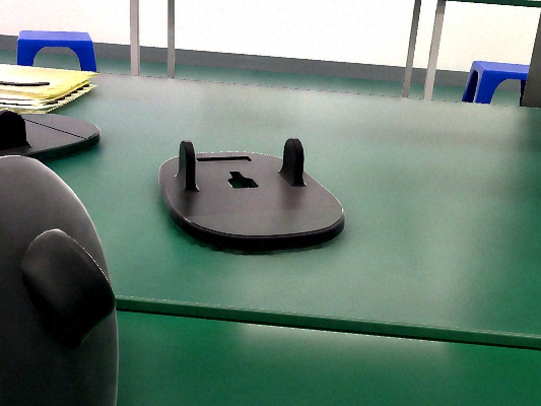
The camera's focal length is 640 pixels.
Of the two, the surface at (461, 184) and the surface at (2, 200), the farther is the surface at (461, 184).
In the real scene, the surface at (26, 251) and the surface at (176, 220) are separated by 5.7 inches, point to point.
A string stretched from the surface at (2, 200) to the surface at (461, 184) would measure 11.5 inches.
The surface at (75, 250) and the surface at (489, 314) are 6.3 inches apart.
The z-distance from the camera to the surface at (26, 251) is 6.1 inches.
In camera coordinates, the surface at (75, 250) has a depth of 6.2 inches.
